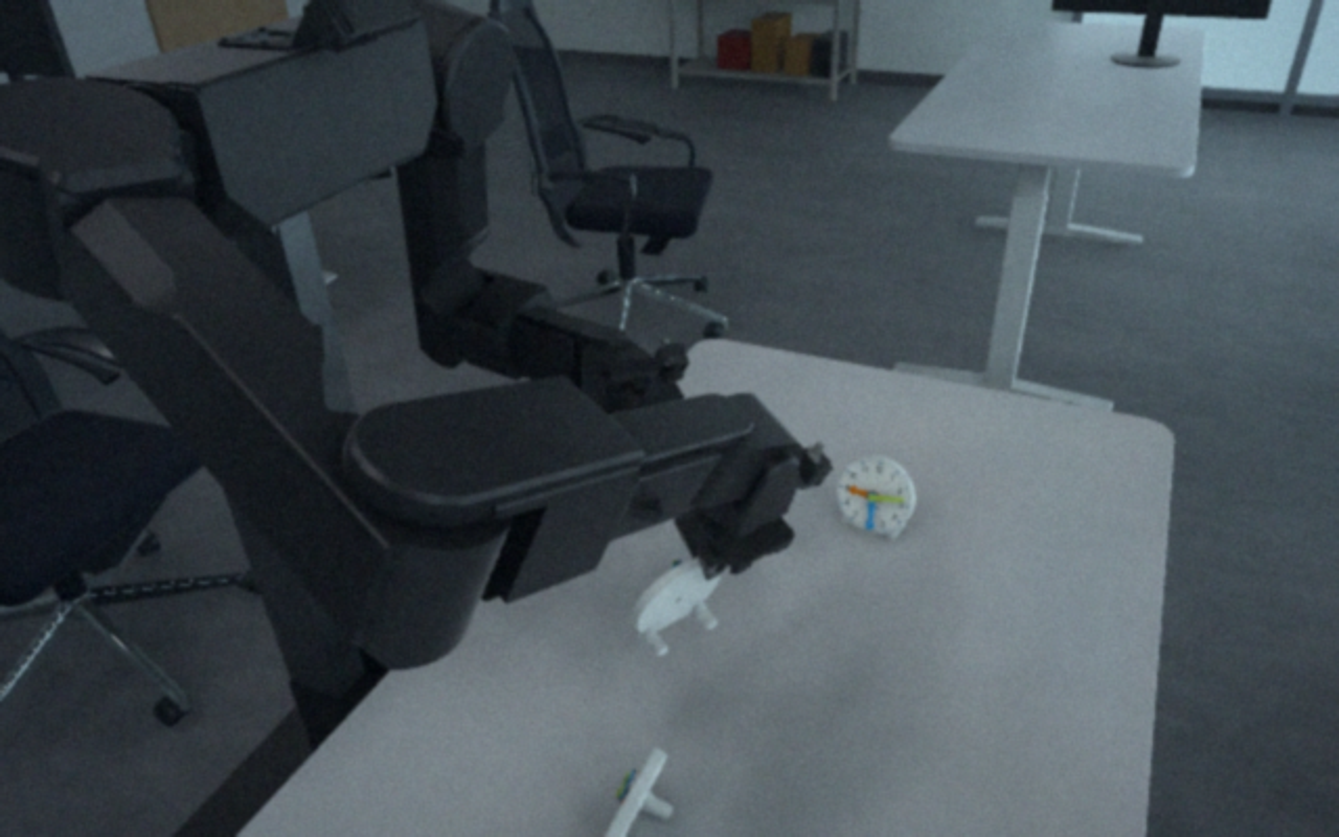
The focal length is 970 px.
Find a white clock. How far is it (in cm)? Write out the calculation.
Pixel: (674, 586)
Edge pixels: (646, 644), (707, 579)
Size in the image = sqrt((707 - 646)^2 + (644 - 579)^2) = 89 px
True size: about 7.9 cm
Distance = focal length * true size / size in the image = 970 * 7.9 / 89 = 86.1 cm
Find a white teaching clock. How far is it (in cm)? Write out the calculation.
Pixel: (871, 496)
Edge pixels: (837, 481), (913, 507)
Size in the image = sqrt((913 - 837)^2 + (507 - 481)^2) = 80 px
True size: about 9.4 cm
Distance = focal length * true size / size in the image = 970 * 9.4 / 80 = 114.0 cm
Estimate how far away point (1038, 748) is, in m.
0.878
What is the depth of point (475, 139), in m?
0.982
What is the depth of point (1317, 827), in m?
1.612
